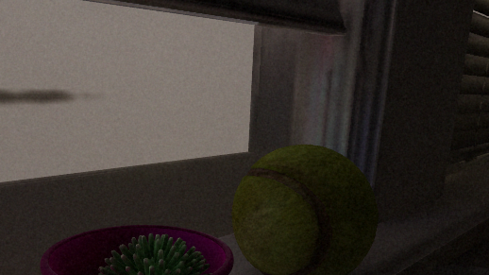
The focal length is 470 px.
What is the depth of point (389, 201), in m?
0.315
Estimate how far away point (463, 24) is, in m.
0.349
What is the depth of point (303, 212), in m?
0.178
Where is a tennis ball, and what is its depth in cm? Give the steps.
Pixel: (303, 234)
Edges: (248, 172), (362, 260)
Size in pixels = √((362 - 248)² + (260 - 172)²) = 144 px
Real size ≈ 5.9 cm
Distance from the camera = focal length × real size / size in pixels = 470 × 5.9 / 144 = 19.3 cm
